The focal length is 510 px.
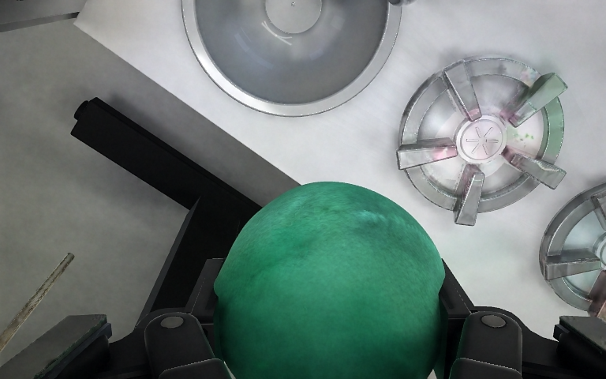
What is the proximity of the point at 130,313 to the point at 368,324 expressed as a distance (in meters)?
0.993

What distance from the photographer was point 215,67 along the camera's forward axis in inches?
15.78

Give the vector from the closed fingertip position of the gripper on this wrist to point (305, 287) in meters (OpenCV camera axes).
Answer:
(-0.006, -0.007, -0.048)

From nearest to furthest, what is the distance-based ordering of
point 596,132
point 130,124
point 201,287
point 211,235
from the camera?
point 201,287, point 596,132, point 211,235, point 130,124

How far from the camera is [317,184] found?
13.9cm

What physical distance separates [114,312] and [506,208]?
822 millimetres

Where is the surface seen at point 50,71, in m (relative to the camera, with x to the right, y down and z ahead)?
(-0.408, -0.191, 0.831)

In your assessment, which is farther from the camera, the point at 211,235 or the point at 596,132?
the point at 211,235

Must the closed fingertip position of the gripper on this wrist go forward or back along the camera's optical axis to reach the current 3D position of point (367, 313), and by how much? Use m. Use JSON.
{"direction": "back", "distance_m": 0.047}

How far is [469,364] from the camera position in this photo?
0.295 ft

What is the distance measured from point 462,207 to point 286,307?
336 mm

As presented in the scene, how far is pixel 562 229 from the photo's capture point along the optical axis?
44.4 cm

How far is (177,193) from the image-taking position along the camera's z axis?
84.6 cm

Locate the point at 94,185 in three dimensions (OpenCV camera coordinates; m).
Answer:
(-0.370, -0.006, 0.910)

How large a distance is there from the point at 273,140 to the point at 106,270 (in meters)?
0.682

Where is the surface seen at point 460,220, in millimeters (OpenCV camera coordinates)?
(131, 26, 427)

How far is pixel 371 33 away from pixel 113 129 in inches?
20.65

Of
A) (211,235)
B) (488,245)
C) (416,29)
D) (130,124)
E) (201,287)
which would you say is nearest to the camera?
(201,287)

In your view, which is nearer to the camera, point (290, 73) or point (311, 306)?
point (311, 306)

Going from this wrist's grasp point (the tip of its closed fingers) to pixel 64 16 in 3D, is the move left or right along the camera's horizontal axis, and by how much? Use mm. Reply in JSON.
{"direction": "left", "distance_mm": 183}

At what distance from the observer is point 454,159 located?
42.8cm

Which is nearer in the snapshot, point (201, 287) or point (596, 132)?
point (201, 287)

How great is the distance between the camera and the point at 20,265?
97.3 centimetres

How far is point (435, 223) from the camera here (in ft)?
1.496

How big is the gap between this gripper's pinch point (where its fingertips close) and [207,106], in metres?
0.284

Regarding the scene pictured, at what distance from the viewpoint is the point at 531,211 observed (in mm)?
451

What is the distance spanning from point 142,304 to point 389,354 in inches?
38.24
